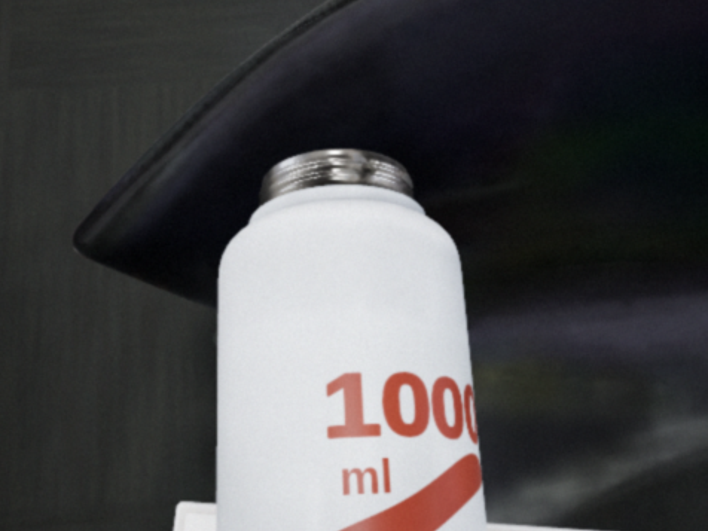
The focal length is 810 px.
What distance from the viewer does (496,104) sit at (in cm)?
40.5

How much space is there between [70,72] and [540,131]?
0.973m

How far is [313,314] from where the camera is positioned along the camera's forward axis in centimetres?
25.3

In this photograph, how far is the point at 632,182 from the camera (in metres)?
0.503

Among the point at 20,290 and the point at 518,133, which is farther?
the point at 20,290

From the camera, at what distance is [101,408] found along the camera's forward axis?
1051 millimetres

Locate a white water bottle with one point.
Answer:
(314,435)

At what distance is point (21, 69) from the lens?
4.016 feet

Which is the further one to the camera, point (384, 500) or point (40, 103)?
point (40, 103)

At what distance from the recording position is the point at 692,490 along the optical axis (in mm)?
572

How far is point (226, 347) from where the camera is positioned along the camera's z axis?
27.1cm

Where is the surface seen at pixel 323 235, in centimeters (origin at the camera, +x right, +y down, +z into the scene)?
(-1.0, -1.0, 26.1)

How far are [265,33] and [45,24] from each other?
343 millimetres

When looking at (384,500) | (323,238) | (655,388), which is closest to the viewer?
(384,500)

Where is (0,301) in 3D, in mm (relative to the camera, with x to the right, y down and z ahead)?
(-483, 49, 1100)

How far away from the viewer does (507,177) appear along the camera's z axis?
0.476 m

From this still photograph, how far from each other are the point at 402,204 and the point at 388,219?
0.88 inches

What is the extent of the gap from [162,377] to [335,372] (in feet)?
2.832
